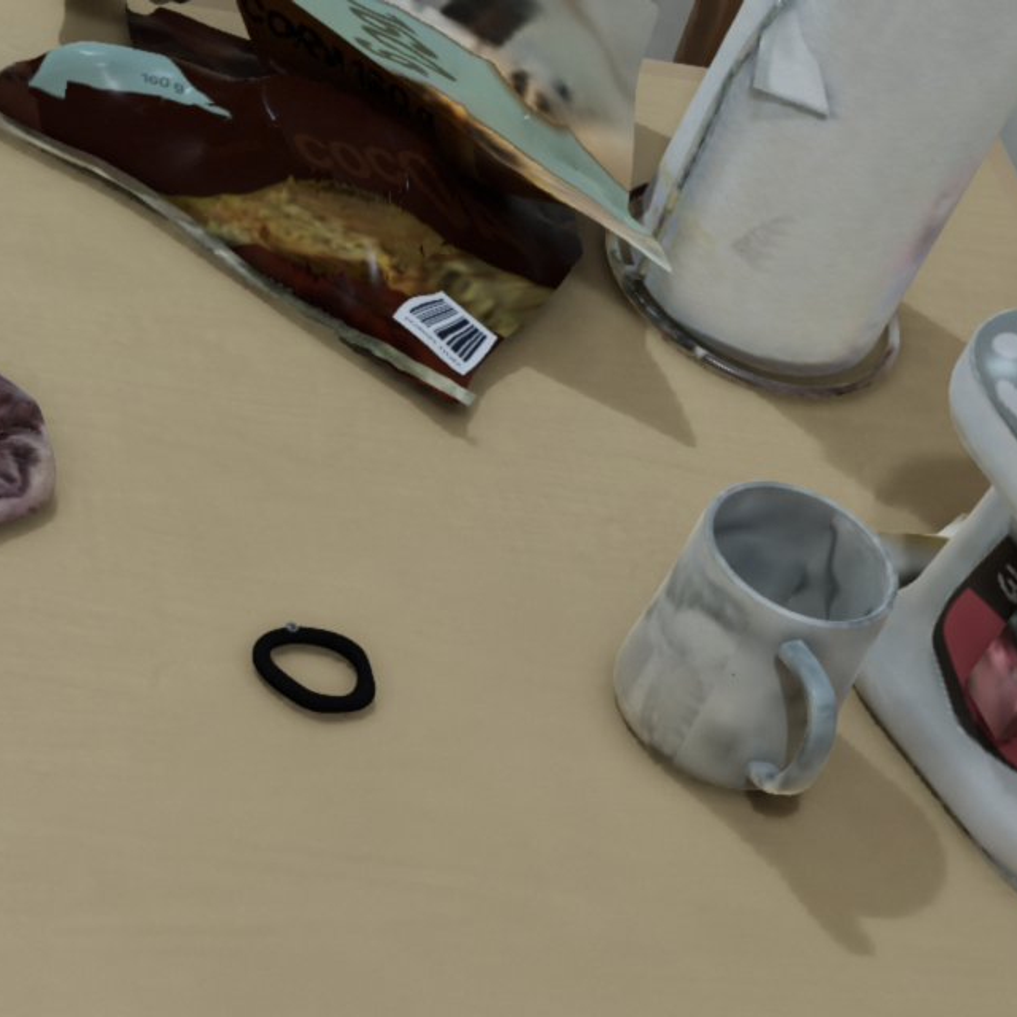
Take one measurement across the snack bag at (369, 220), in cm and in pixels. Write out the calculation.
Actual size ~ 25.5 cm
Opposite edges: (72, 43), (530, 317)
Size in pixels = sqrt((530 - 72)**2 + (317 - 43)**2) = 534 px
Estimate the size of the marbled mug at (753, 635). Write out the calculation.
Actual size ~ 13.8 cm
Opposite edges: (693, 775), (815, 491)
Size in pixels = sqrt((815 - 693)**2 + (775 - 491)**2) = 309 px
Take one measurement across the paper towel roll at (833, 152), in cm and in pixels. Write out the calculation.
Actual size ~ 13.9 cm
Opposite edges: (700, 85), (951, 213)
Size in pixels = sqrt((951 - 700)**2 + (213 - 85)**2) = 282 px
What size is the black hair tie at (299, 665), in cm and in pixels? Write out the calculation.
Actual size ~ 5.5 cm
Opposite edges: (252, 654), (374, 683)
Size in pixels = sqrt((374 - 252)**2 + (683 - 654)**2) = 125 px
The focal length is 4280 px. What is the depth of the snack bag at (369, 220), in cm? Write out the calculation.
Distance = focal length * actual size / size in pixels = 4280 * 25.5 / 534 = 204.4 cm
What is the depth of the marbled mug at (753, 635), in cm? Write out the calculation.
Distance = focal length * actual size / size in pixels = 4280 * 13.8 / 309 = 191.1 cm
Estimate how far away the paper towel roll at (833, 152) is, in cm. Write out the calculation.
Distance = focal length * actual size / size in pixels = 4280 * 13.9 / 282 = 211.0 cm
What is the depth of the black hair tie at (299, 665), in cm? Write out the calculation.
Distance = focal length * actual size / size in pixels = 4280 * 5.5 / 125 = 188.3 cm
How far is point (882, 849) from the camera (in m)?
1.907
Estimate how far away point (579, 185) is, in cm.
206.7
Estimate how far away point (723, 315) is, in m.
2.124
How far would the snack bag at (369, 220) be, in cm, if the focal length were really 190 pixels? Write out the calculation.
Distance = focal length * actual size / size in pixels = 190 * 25.5 / 534 = 9.1 cm
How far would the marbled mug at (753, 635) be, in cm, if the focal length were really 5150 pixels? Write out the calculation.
Distance = focal length * actual size / size in pixels = 5150 * 13.8 / 309 = 230.0 cm
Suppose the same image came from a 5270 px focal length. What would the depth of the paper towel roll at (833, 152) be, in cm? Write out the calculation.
Distance = focal length * actual size / size in pixels = 5270 * 13.9 / 282 = 259.8 cm
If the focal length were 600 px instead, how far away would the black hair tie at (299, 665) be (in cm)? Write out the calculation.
Distance = focal length * actual size / size in pixels = 600 * 5.5 / 125 = 26.4 cm
